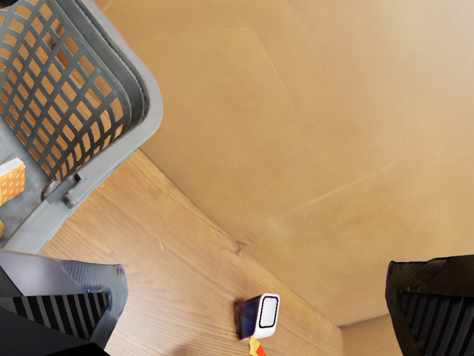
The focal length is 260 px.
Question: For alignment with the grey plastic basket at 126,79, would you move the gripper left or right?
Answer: left

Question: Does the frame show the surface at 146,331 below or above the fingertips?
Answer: below

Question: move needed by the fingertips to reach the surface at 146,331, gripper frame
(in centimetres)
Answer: left 19.9; down 23.9; forward 26.8

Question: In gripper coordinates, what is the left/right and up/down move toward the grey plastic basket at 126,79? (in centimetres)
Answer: left 14.0; up 13.9

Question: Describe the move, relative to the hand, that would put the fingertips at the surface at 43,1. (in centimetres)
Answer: left 25.3; up 25.1; forward 10.0

